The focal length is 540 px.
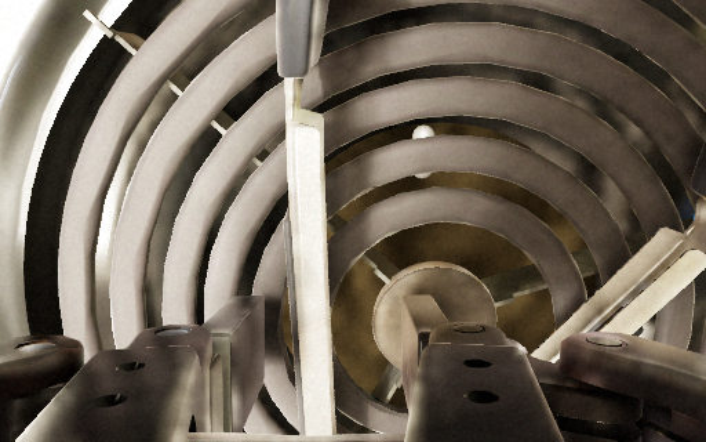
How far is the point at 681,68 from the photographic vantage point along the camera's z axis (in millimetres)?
115

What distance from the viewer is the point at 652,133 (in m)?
0.120

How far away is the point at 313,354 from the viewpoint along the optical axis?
11.5cm

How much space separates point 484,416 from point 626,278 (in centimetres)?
9.3

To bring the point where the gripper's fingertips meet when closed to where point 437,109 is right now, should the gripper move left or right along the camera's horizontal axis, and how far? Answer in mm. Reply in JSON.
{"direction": "right", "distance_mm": 23}

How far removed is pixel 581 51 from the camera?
0.374 feet

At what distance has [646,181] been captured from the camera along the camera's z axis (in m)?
0.122

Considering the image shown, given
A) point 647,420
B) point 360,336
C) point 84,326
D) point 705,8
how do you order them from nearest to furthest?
1. point 647,420
2. point 705,8
3. point 84,326
4. point 360,336

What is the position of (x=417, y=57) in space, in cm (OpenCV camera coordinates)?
(1.4, -3.5, 11.4)

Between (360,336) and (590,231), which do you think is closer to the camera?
(590,231)

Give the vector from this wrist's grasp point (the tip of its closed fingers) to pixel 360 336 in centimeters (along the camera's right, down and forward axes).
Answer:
(0.7, 1.0, 4.5)

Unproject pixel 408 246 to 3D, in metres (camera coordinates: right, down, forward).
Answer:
(0.017, 0.008, 0.166)

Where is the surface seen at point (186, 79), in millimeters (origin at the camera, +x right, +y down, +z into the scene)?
(-40, -34, 131)

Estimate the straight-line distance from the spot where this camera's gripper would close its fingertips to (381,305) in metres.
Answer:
0.014

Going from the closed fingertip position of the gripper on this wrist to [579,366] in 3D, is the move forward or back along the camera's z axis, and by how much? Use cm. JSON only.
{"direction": "back", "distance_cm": 5.6}

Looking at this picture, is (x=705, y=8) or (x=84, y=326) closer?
(x=705, y=8)

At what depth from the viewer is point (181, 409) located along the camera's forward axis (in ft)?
0.154

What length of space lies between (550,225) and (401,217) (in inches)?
2.45

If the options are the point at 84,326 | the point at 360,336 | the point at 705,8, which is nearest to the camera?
the point at 705,8

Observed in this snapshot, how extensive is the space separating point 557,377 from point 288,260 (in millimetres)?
53

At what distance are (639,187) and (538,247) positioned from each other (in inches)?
1.02

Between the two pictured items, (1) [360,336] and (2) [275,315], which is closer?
(2) [275,315]

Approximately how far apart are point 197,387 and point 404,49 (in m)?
0.081

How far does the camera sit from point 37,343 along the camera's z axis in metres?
0.082

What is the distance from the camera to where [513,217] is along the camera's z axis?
4.92 inches

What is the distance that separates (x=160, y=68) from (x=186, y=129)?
1.4cm

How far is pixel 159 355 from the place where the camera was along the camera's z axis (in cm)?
5.8
